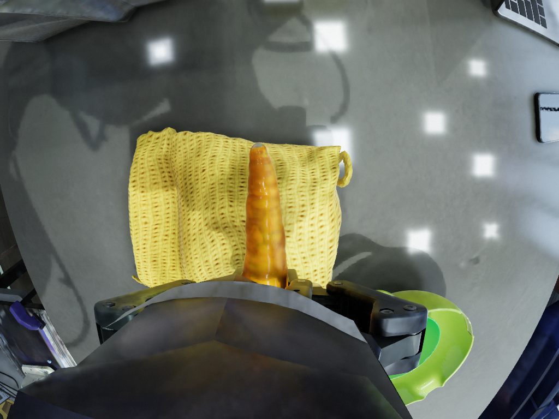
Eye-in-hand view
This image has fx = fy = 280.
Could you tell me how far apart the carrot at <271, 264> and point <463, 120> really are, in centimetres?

About 27.1 centimetres.

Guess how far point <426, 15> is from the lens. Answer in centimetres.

Roughly 21.9 centimetres.

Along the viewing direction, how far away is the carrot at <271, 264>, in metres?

Roughly 0.163 metres.

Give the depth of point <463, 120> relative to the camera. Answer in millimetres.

The camera is 259 millimetres from point <463, 120>.

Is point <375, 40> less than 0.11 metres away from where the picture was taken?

Nope

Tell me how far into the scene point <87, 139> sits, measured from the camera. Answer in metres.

0.242 metres.

